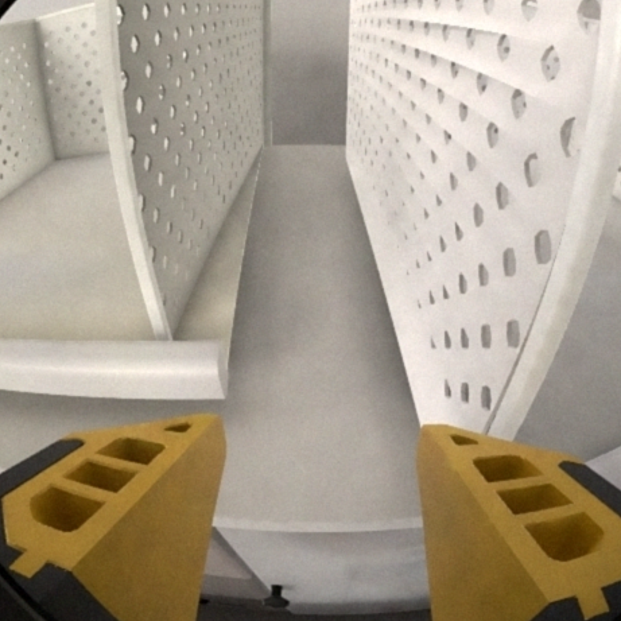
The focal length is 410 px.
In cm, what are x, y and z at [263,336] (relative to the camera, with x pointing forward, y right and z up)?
(25.4, -3.0, -1.6)

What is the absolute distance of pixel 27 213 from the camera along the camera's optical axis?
0.342 meters

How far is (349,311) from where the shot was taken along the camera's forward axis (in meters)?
0.269

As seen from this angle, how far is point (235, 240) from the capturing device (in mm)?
288

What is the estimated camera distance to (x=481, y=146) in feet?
0.357

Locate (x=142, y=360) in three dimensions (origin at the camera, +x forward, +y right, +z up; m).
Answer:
(0.172, -0.076, -0.024)

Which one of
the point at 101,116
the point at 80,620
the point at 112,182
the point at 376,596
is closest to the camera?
the point at 80,620

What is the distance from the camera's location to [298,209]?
38.0 cm

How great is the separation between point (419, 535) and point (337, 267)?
20.0 centimetres

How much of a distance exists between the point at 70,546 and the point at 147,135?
16.4 cm

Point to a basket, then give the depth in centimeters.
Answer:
[18, 266], 26.5 centimeters

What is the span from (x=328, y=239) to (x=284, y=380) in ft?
0.501

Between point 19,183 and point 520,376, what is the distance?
562mm

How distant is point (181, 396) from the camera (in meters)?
0.181

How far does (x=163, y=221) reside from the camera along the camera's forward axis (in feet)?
0.620

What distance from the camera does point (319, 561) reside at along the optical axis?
0.265m

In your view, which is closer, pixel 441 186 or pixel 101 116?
pixel 441 186

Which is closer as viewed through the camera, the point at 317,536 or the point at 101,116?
the point at 317,536
